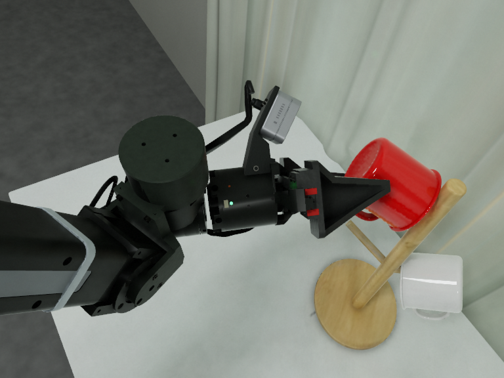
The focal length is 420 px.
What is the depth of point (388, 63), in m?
0.585
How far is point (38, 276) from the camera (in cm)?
23.0
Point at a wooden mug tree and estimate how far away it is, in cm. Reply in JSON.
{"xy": [356, 315], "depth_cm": 61.0}
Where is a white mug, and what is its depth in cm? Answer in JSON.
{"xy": [417, 277], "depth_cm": 48.9}
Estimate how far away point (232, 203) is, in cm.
35.7
